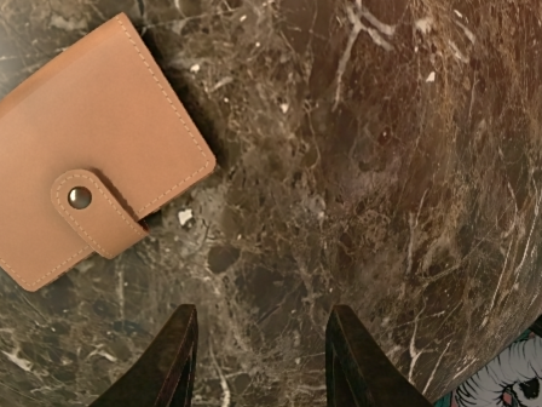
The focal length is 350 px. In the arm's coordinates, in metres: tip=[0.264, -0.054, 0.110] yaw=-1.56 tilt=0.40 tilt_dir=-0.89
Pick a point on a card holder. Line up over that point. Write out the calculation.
Card holder: pixel (132, 153)
Where the gripper would land: (209, 226)
Gap right in the picture ≈ -0.034 m
Gap up in the picture ≈ 0.040 m
Picture right, in the arm's axes = (cos(yaw), sin(yaw)) = (cos(-1.56), sin(-1.56)) = (0.011, -1.000)
Picture up, in the arm's axes = (-sin(yaw), cos(yaw)) = (1.000, 0.011)
Move = gap right * picture right + gap up * picture up = -0.034 * (0.011, -1.000) + 0.040 * (1.000, 0.011) = (0.040, 0.034) m
New position = tip + move = (0.264, -0.054) + (0.040, 0.034) = (0.304, -0.020) m
Distance to move = sqrt(0.040^2 + 0.034^2) = 0.052 m
Lined up before the move (within 0.02 m)? 0.052 >= 0.02, so no
